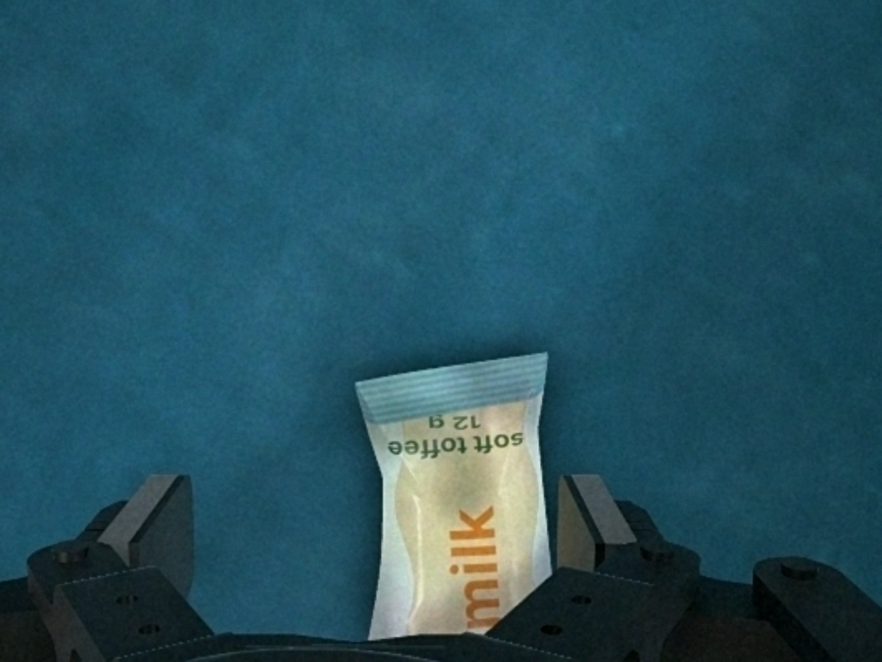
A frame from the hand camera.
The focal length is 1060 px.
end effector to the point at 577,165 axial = 4 cm.
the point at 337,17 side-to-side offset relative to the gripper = Left: 1 cm.
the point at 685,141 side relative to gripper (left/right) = Right.
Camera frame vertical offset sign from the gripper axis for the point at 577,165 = Up.
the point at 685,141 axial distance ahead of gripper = 4 cm.
